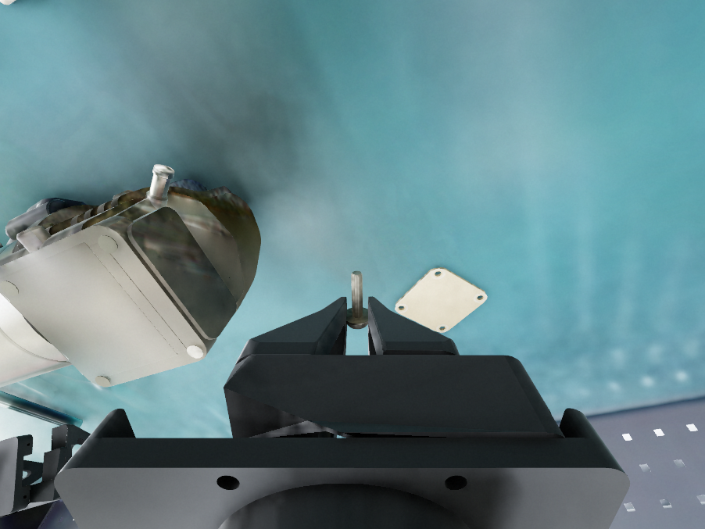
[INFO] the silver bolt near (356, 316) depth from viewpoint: 158 mm
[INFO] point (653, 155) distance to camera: 238 mm
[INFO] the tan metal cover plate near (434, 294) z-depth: 327 mm
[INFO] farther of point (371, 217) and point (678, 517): Point (678, 517)
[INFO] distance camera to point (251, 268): 228 mm
